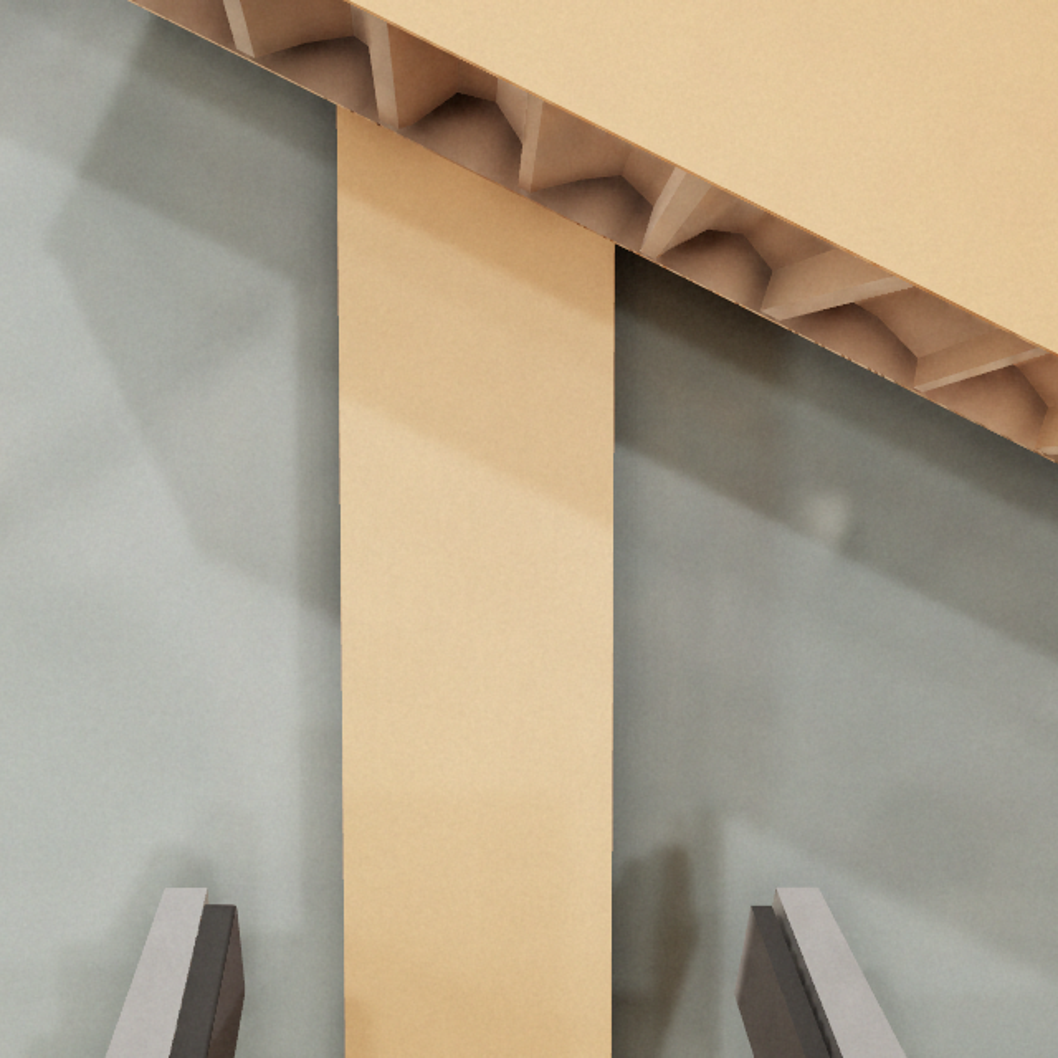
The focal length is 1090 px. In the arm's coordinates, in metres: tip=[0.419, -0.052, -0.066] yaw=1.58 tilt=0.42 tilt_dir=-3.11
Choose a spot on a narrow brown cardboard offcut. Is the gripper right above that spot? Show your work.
Narrow brown cardboard offcut: pixel (505, 473)
Going straight down, the gripper lands at: (478, 860)
Gap right in the picture ≈ 0.001 m
Gap up in the picture ≈ 0.047 m
Picture right, in the arm's axes = (cos(yaw), sin(yaw)) = (cos(1.58), sin(1.58)) = (-0.009, 1.000)
Picture up, in the arm's axes = (-sin(yaw), cos(yaw)) = (-1.000, -0.009)
Move = gap right · picture right + gap up · picture up = 0.001 · (-0.009, 1.000) + 0.047 · (-1.000, -0.009) = (-0.047, 0.001) m
Goal = tip + move = (0.419, -0.052) + (-0.047, 0.001) = (0.372, -0.051) m
Distance to move = √((-0.047)² + 0.001²) = 0.047 m
Lined up (within 0.02 m)? 0.047 ≥ 0.02, so no
